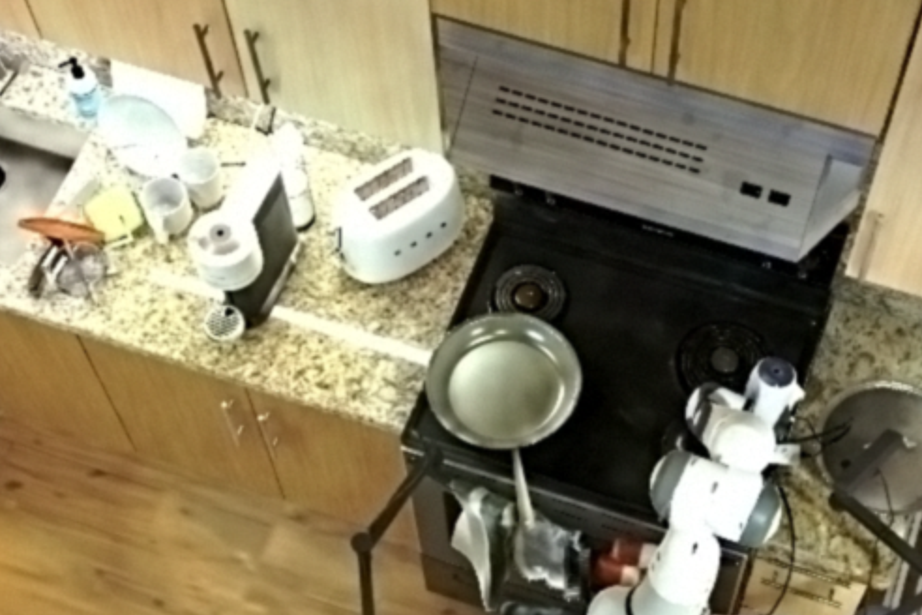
Could you tell me the width of the white toaster at (390,199)?
=> 0.30 metres
